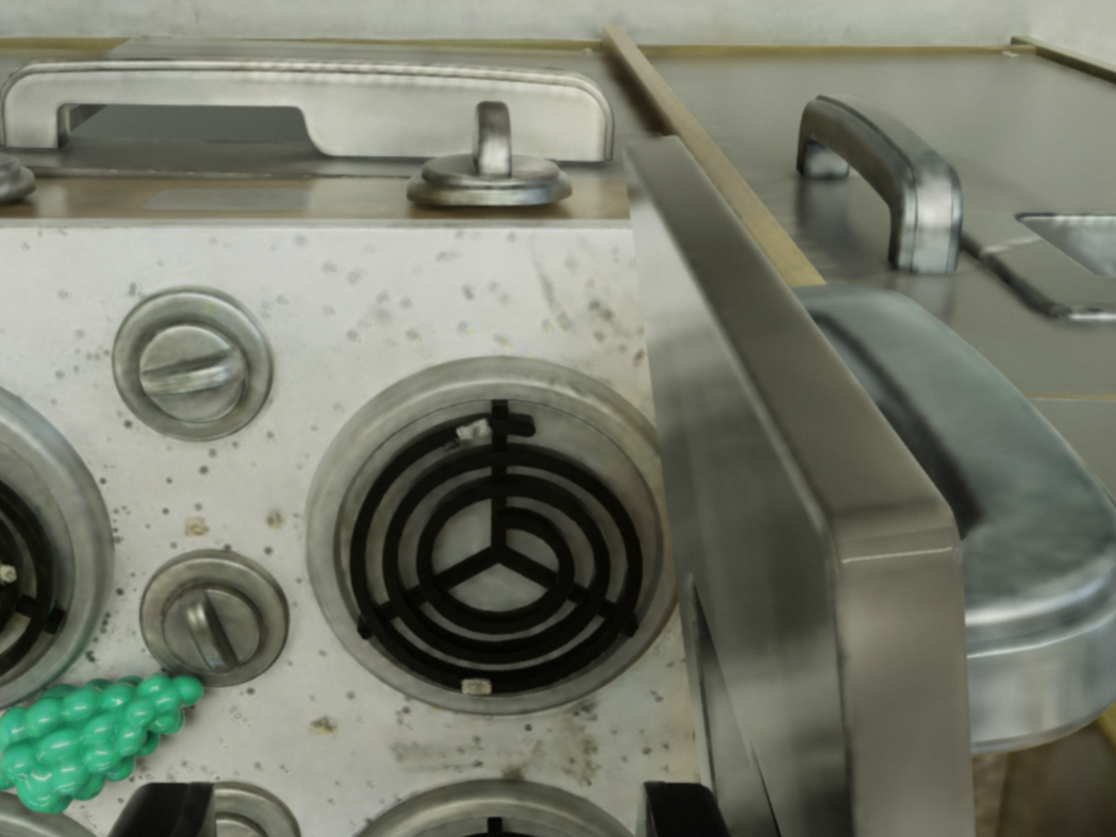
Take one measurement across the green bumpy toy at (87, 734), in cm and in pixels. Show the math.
True span ~ 4.0 cm
Edge pixels: (61, 683), (111, 781)
Span in pixels = sqrt((111 - 61)**2 + (781 - 683)**2) = 110 px
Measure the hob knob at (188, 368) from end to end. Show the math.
True span ~ 3.6 cm
Edge pixels: (144, 346), (243, 396)
Span in pixels = sqrt((243 - 144)**2 + (396 - 346)**2) = 111 px
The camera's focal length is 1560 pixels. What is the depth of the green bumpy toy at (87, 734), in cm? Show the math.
Depth = focal length * true span / span in pixels = 1560 * 4.0 / 110 = 56.7 cm
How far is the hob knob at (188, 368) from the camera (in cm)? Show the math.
Depth = focal length * true span / span in pixels = 1560 * 3.6 / 111 = 50.6 cm
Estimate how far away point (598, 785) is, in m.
0.59
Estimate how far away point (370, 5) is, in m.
1.02
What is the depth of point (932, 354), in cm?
20.3
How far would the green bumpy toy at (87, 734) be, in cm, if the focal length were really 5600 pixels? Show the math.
Depth = focal length * true span / span in pixels = 5600 * 4.0 / 110 = 203.6 cm
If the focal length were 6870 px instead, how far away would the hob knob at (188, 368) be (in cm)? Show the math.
Depth = focal length * true span / span in pixels = 6870 * 3.6 / 111 = 222.8 cm
